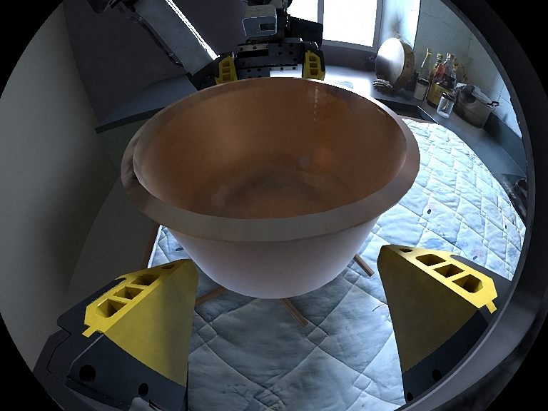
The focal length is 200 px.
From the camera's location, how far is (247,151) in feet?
0.934

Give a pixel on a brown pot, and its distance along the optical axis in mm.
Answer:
[313, 150], 270 mm

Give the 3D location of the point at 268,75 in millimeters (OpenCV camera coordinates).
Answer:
(-9, -210, 280)

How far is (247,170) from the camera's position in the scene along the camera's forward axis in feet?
0.957

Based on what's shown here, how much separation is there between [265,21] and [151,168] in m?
0.212

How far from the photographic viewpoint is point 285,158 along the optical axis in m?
0.296

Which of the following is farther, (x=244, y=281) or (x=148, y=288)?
(x=244, y=281)

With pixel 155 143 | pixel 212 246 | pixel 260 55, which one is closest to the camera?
pixel 212 246

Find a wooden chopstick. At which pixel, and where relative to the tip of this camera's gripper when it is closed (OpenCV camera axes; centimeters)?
(299, 317), offset (1.8, 8.1, 8.1)

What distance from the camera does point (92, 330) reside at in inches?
1.28

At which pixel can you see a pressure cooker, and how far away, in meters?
(475,110), 0.558 meters

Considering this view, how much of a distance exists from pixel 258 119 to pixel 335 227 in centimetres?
22.3

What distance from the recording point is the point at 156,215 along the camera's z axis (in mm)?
78

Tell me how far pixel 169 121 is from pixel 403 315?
0.234 metres

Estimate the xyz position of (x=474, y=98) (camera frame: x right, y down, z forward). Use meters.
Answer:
(0.913, -0.490, 0.501)

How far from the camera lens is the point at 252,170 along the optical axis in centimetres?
29.3

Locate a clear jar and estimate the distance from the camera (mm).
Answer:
[443,110], 608 mm

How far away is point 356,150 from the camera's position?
0.211 m

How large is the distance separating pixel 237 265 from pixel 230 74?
0.238 m

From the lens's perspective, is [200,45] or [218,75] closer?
[218,75]

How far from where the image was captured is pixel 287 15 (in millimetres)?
170
